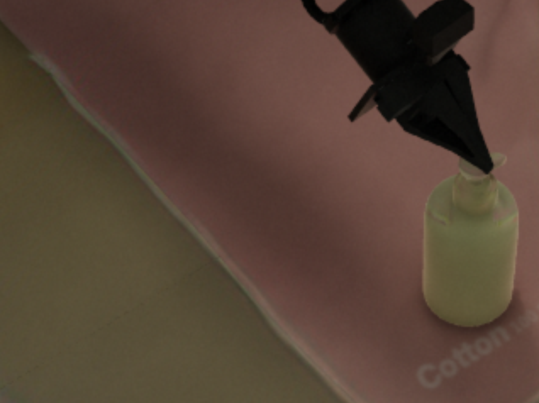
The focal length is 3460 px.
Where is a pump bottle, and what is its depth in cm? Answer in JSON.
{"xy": [465, 244], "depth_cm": 269.5}
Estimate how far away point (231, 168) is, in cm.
286.8
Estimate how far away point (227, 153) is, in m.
2.877
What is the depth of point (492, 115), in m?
2.911
